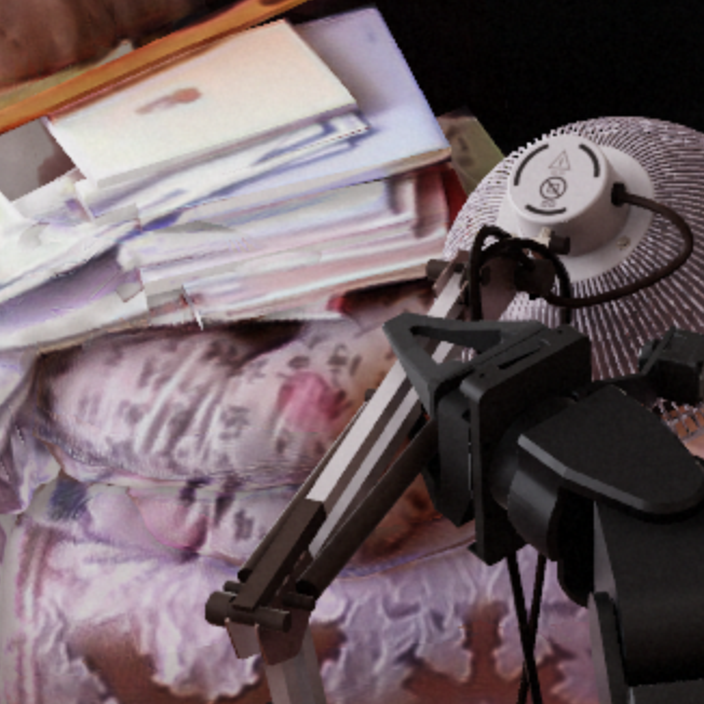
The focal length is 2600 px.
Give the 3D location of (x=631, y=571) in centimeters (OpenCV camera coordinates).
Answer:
(11.3, 8.9, 105.0)

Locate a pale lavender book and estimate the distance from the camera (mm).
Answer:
(346, 150), 1697 mm

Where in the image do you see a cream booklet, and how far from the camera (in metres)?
(195, 109), 1.758 metres

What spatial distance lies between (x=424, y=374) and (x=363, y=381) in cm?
48.1

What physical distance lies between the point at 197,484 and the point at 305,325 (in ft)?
0.401

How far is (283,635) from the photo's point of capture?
43.34 inches

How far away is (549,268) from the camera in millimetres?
1267

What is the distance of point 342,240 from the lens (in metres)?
1.668

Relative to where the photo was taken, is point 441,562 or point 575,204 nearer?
point 575,204

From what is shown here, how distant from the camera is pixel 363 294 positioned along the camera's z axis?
165.7 centimetres

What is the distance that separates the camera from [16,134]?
6.067 feet

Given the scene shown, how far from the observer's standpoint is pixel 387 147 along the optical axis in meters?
1.691

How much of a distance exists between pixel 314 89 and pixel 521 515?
2.260ft

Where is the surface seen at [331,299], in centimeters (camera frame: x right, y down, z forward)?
(-1.3, -3.3, 165.1)

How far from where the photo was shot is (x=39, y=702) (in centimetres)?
170.0

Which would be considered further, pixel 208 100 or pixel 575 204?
pixel 208 100

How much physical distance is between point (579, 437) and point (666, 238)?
238 mm

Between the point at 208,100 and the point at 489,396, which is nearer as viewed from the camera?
the point at 489,396

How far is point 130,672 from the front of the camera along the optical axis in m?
1.687
